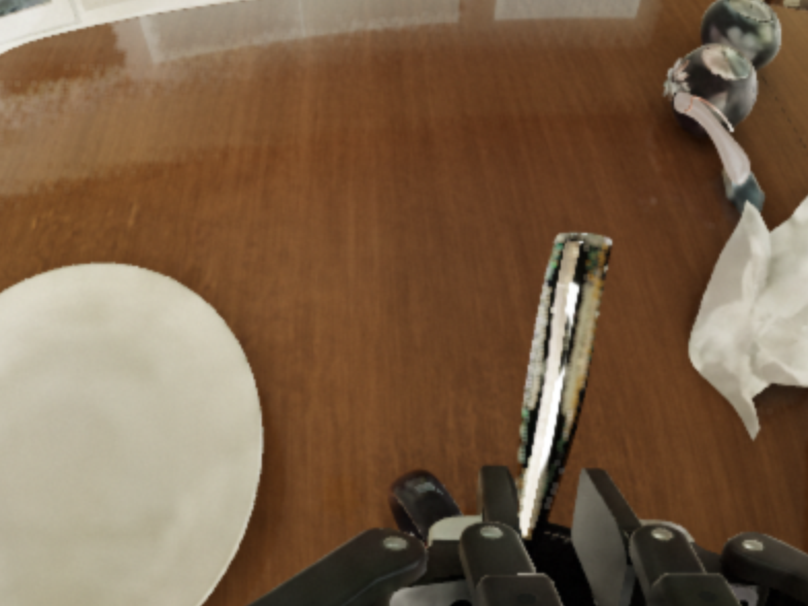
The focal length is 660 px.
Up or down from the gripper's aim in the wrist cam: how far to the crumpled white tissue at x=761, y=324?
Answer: Jog 19 millimetres up.
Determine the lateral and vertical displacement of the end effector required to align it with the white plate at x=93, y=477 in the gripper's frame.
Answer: It's 192 millimetres to the left and 46 millimetres down.
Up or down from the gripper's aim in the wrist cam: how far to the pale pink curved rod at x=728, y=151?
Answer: Jog 119 millimetres up.
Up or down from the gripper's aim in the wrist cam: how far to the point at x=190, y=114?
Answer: Jog 149 millimetres up.
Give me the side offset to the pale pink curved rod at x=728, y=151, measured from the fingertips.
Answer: About 164 millimetres to the right.
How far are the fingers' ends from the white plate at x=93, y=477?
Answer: approx 227 millimetres
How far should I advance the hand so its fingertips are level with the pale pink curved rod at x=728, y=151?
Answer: Around 249 millimetres forward.
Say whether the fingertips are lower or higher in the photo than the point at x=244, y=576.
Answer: The fingertips are higher in the photo.
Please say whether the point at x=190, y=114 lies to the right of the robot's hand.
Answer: nope
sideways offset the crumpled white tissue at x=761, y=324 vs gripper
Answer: Something like 152 millimetres to the right.
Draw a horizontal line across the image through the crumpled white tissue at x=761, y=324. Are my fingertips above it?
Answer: Nope.
